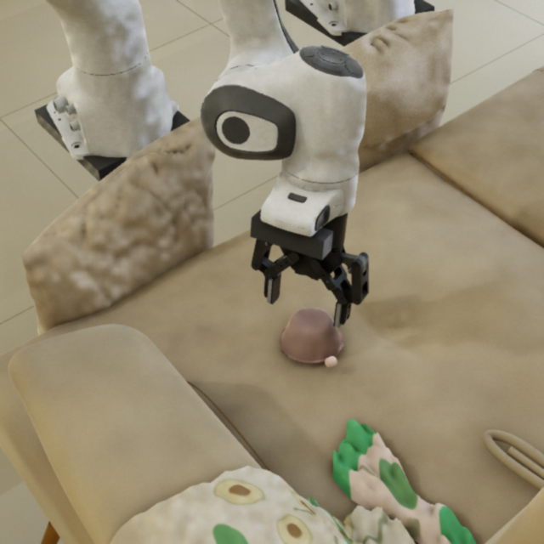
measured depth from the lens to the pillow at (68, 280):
133.4 cm
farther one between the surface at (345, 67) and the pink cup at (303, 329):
the pink cup at (303, 329)
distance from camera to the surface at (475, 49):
242.8 cm
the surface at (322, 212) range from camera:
110.4 cm
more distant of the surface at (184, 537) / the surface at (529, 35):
the surface at (529, 35)
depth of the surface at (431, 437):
115.7 cm
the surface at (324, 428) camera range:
117.6 cm
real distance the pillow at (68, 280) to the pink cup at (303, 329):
32.6 cm
